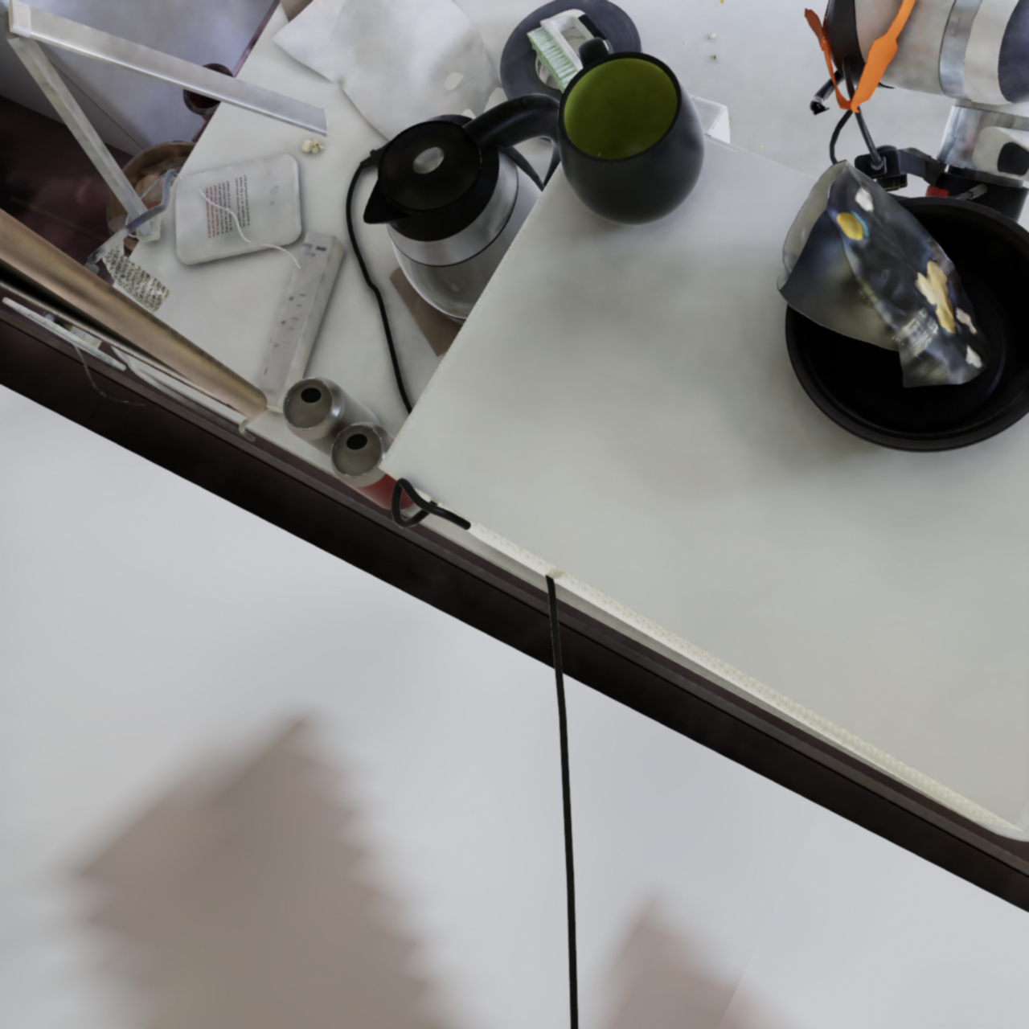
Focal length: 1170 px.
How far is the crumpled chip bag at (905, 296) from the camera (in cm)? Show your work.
Real size: about 16.2 cm
Edge pixels: (796, 217), (990, 358)
Size in the image = sqrt((990 - 796)^2 + (358 - 217)^2) = 240 px
Distance = focal length * real size / size in the image = 1170 * 16.2 / 240 = 79.0 cm
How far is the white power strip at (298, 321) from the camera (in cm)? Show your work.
Real size: about 4.5 cm
Edge pixels: (279, 315), (318, 328)
Size in the image = sqrt((318 - 279)^2 + (328 - 315)^2) = 41 px
Distance = focal length * real size / size in the image = 1170 * 4.5 / 41 = 128.4 cm
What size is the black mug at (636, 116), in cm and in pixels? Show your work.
Real size: about 11.6 cm
Edge pixels: (603, 219), (656, 57)
Size in the image = sqrt((656 - 603)^2 + (219 - 57)^2) = 170 px
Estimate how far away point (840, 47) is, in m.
0.937
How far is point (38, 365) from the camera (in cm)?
233.4
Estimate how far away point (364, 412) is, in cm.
122.6
